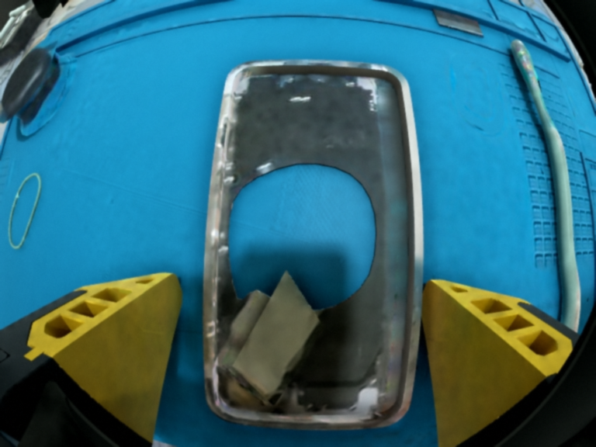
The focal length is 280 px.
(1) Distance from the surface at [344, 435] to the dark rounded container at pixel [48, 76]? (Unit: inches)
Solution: Approx. 10.1 inches
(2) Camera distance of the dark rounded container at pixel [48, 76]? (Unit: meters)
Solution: Approx. 0.105 meters
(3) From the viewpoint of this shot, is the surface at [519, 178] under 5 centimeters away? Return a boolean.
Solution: False
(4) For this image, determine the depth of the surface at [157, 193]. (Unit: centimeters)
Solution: Approx. 10.8 centimeters
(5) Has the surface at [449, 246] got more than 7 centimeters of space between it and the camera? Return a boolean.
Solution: True
